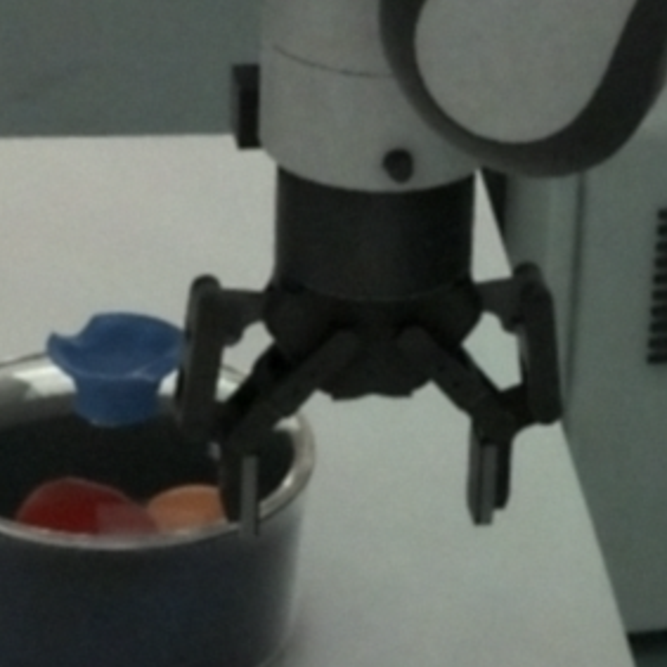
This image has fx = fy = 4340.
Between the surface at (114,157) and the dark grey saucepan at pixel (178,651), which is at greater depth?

The surface at (114,157)

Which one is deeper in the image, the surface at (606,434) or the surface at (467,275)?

The surface at (606,434)

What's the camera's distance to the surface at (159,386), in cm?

182 cm

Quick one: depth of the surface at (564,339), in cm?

312 cm

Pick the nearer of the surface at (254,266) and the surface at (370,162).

The surface at (370,162)

